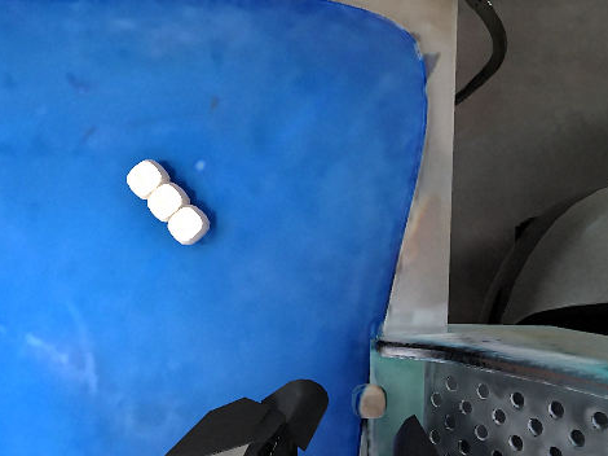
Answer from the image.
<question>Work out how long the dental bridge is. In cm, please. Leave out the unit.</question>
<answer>2.5</answer>
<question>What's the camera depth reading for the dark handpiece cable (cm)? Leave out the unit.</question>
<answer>16.3</answer>
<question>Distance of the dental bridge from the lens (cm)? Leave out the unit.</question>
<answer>15.7</answer>
